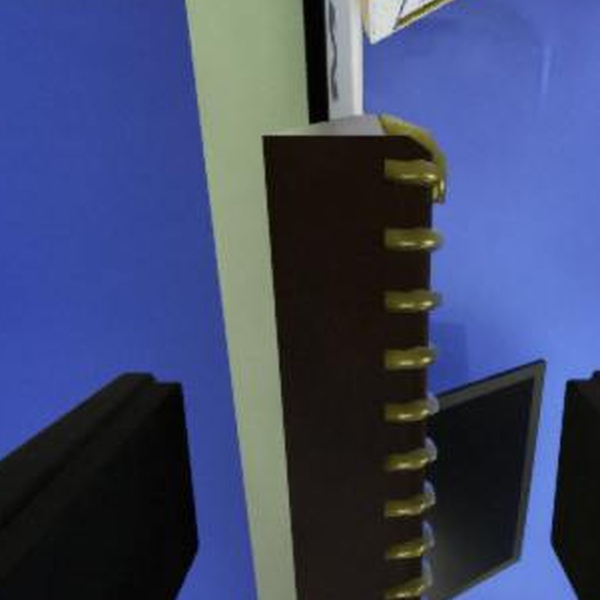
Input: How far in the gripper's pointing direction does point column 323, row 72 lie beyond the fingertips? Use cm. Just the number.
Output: 5.2
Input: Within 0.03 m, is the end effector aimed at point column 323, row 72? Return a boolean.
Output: False
